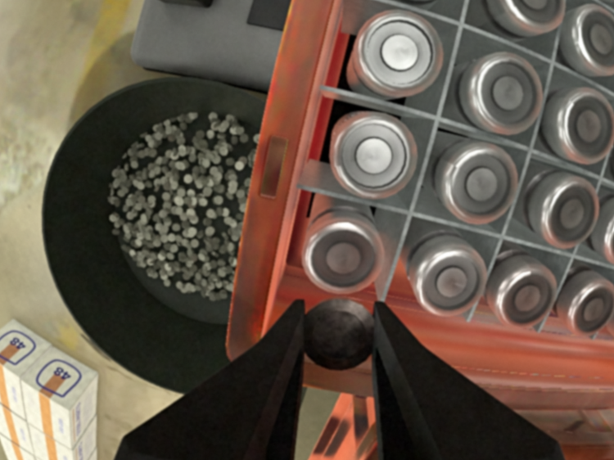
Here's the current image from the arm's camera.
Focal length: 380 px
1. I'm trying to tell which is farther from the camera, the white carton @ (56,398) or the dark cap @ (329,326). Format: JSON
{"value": "white carton"}
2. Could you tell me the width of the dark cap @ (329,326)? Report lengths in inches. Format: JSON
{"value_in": 0.8}
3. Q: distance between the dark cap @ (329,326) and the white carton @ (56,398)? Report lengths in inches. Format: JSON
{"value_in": 59.2}
